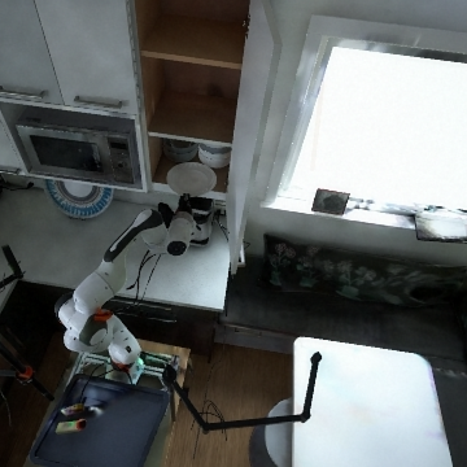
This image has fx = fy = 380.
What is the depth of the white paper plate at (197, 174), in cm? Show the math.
Real span ≈ 22.5 cm
Edge pixels: (166, 179), (216, 179)
Span in pixels = 216 - 166 = 50 px
Distance from the camera = focal length · real span / span in pixels = 380 · 22.5 / 50 = 171.0 cm
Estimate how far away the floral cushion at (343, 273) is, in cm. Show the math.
Real span ≈ 121.2 cm
Edge pixels: (263, 261), (456, 292)
Span in pixels = √((456 - 263)² + (292 - 261)²) = 195 px
Distance from the camera = focal length · real span / span in pixels = 380 · 121.2 / 195 = 236.2 cm
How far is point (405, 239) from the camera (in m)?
2.30
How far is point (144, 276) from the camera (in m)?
2.04
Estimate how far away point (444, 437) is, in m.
1.80
